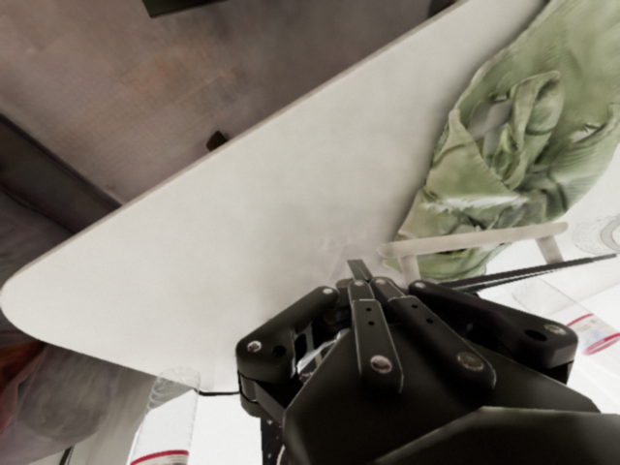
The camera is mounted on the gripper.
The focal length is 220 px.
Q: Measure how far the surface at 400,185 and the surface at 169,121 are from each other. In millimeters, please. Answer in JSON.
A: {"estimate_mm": 865}
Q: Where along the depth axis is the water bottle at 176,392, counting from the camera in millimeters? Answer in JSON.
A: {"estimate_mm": 302}
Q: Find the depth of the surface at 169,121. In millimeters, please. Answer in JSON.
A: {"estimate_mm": 761}
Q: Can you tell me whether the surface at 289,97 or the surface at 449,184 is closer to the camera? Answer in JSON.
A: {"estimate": "surface at 449,184"}
